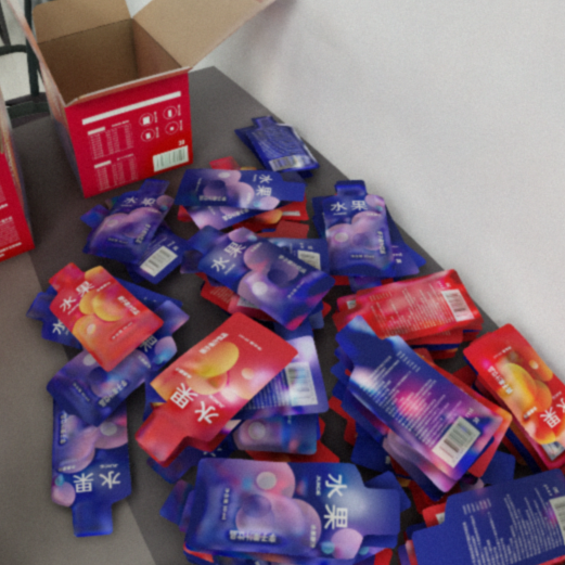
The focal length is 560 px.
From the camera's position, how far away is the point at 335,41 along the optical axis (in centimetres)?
60.5

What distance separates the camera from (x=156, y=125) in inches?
24.53

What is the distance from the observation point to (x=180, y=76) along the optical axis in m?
0.595

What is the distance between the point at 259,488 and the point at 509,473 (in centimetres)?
21.5

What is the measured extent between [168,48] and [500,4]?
403 millimetres

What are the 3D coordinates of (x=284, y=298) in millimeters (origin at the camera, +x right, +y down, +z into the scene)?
(2, 14, 470)

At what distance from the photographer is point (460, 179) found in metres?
0.524

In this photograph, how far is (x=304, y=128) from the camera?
746 millimetres

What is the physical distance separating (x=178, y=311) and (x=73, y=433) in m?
0.142

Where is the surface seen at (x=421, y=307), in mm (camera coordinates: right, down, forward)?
(127, 22, 497)

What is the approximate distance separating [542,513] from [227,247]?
347mm

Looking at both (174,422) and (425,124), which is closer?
(174,422)

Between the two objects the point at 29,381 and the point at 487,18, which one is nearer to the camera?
the point at 487,18

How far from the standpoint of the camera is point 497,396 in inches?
17.43

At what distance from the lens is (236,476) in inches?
13.75

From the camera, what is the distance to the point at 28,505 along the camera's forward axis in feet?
1.259

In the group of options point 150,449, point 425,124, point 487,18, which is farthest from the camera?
point 425,124
